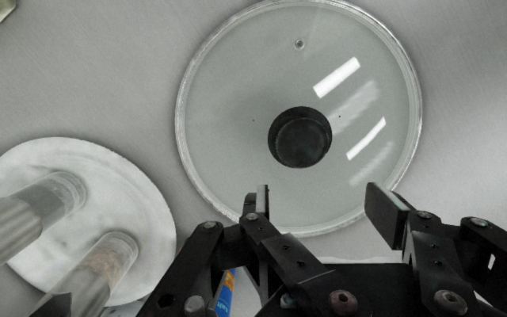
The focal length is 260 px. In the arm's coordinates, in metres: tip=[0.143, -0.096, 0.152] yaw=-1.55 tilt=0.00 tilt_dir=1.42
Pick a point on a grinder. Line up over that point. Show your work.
Grinder: pixel (46, 192)
Spot straight below the gripper: (300, 160)
Gap right in the image ≈ -0.249 m
Gap up in the image ≈ -0.034 m
Image right, in the arm's axes = (cos(yaw), sin(yaw)) = (cos(-1.55), sin(-1.55)) = (0.021, -1.000)
Image up, in the arm's axes = (-sin(yaw), cos(yaw)) = (1.000, 0.021)
Move = gap right × image right + gap up × image up = -0.249 × (0.021, -1.000) + (-0.034) × (1.000, 0.021) = (-0.039, 0.248) m
Target = tip + move = (0.143, -0.096) + (-0.039, 0.248) = (0.104, 0.152) m
Length of the move = √((-0.039)² + 0.248²) = 0.251 m
Lined up already (within 0.02 m)? 0.251 ≥ 0.02, so no
